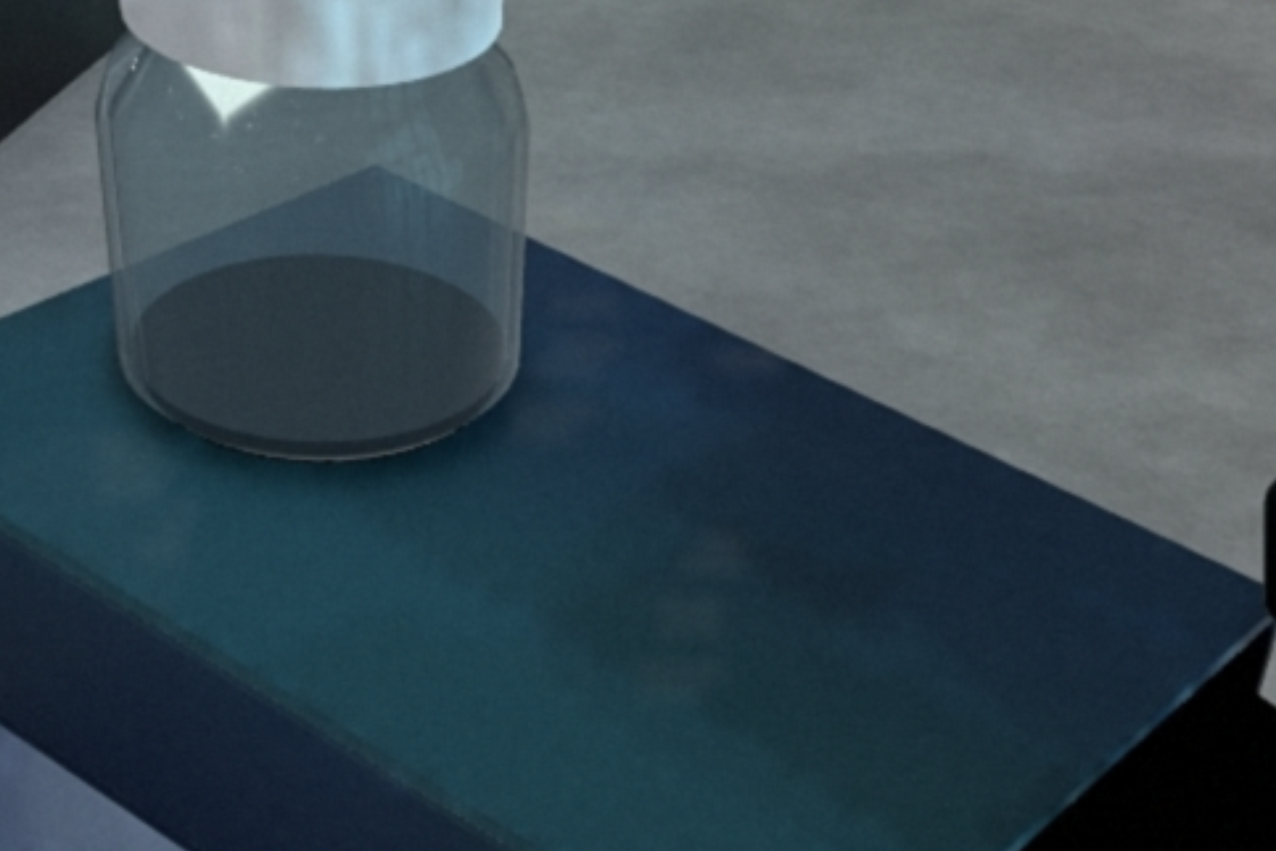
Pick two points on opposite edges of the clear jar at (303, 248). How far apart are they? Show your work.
Physical size ≈ 7.6 cm
Edge pixels: (108, 242), (522, 256)
Size in pixels = sqrt((522 - 108)^2 + (256 - 242)^2) = 414 px
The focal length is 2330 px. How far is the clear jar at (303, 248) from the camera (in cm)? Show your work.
Depth = focal length * physical size / size in pixels = 2330 * 7.6 / 414 = 42.8 cm
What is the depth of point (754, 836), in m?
0.38
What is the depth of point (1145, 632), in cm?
43.0
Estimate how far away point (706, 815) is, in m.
0.38
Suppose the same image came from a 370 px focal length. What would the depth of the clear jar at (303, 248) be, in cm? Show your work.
Depth = focal length * physical size / size in pixels = 370 * 7.6 / 414 = 6.8 cm
